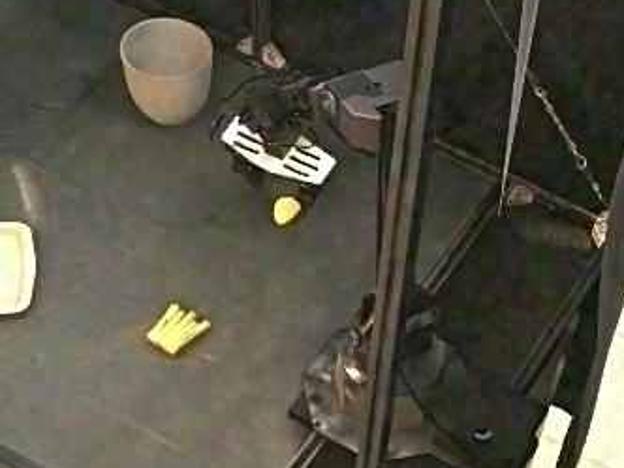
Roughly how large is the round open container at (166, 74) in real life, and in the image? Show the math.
True span ≈ 14.6 cm
Opposite edges: (166, 18), (166, 123)
Span in the image = 123 − 18 = 105 px
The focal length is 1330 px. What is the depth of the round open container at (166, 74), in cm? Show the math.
Depth = focal length × true span / span in the image = 1330 × 14.6 / 105 = 184.9 cm
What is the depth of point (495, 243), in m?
1.867
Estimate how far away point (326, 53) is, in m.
1.948
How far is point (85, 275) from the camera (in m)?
1.740
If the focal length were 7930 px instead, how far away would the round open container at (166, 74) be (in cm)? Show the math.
Depth = focal length × true span / span in the image = 7930 × 14.6 / 105 = 1102.6 cm
